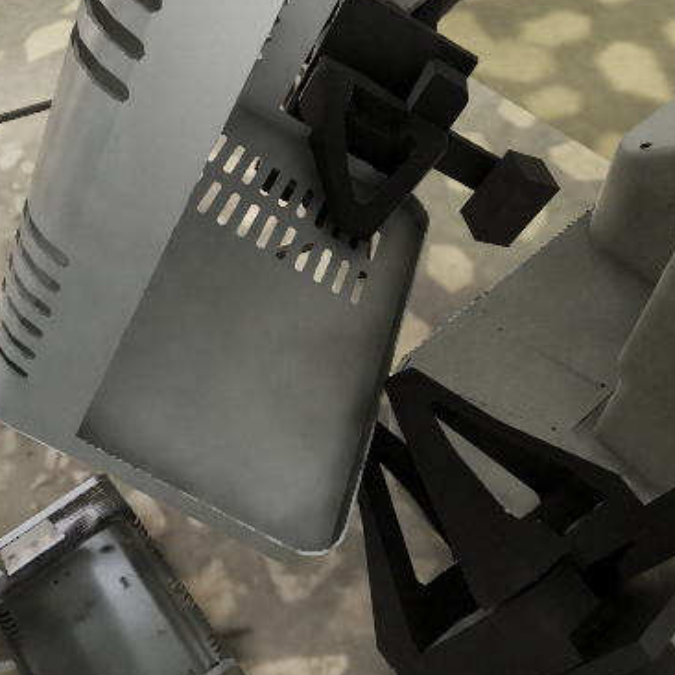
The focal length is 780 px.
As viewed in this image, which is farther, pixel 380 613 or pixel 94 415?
pixel 380 613

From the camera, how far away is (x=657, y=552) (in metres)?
0.289

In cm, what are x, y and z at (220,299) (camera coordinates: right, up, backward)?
(-3.9, 1.2, -26.1)

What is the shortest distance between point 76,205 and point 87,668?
2.641 feet

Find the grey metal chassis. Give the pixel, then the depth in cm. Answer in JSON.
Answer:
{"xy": [133, 321], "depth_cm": 23.7}

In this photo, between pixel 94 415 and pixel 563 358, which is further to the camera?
pixel 563 358

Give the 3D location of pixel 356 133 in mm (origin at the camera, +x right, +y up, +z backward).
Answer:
(8, 88, -346)

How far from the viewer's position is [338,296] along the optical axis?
11.47 inches

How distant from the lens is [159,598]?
2.814ft

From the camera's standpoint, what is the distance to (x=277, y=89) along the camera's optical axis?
0.327 m

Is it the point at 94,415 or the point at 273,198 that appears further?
the point at 273,198

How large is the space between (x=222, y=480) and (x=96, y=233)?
0.305 feet

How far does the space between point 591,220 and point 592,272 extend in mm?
61

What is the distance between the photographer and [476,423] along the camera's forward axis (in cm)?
24.7

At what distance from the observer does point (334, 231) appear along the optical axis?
12.42 inches

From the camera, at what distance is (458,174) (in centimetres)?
41.3

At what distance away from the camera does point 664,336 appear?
53.7 centimetres

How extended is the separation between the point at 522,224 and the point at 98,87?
31.2 cm
